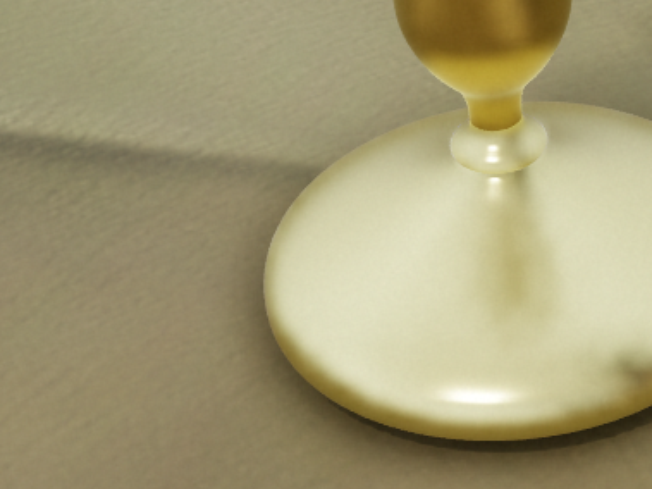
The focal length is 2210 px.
Along the viewing direction, how far away is the brass candle holder located at x=432, y=221? [centimetres] Digits only.
Answer:
30.0
If you measured straight from the brass candle holder located at x=432, y=221 to point x=338, y=286 with a ruler, what would you get? [centimetres] Digits only.
Answer:
1.6
How far does the camera sit from point x=279, y=62? [centimetres] Digits only.
Answer:
37.2
Estimate how far from the lens point x=105, y=80 is. [centimetres] Digits only.
Answer:
37.5
What depth does the camera see point x=157, y=245 at? [centimetres] Digits only.
Answer:
33.7
How far is point x=105, y=80 away from point x=279, y=62? [centimetres] Digits only.
Answer:
3.0
Tell me how far into the scene point x=362, y=117 sits, measured from the camera. [centimetres] Digits only.
Answer:
35.6
